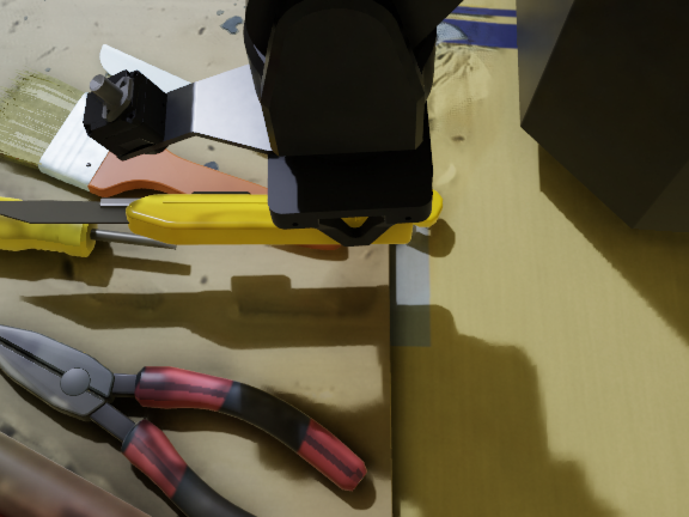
Prompt: In terms of depth, which comes first from the camera: point 299,16 or the yellow utility knife @ 208,229?
Response: point 299,16

Prompt: how far is the yellow utility knife @ 208,229 from point 275,96 in real life
Measure in cm. Leave out the unit.
Response: 14.9

Prompt: I want to know how far point 299,16 is from point 334,24. Measure in cm. Leave out the unit.
Response: 1.1

Prompt: Let me know the depth of point 347,514. Measure in cm. Leave out the unit.
Response: 43.4

